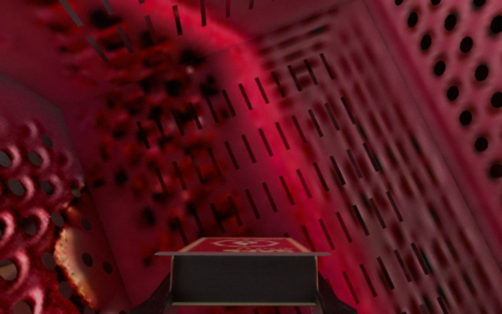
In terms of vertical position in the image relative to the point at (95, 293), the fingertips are further up.
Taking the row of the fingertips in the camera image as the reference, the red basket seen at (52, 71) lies above it.
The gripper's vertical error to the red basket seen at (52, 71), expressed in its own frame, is 0.074 metres up.
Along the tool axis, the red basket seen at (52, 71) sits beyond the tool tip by 0.116 metres.
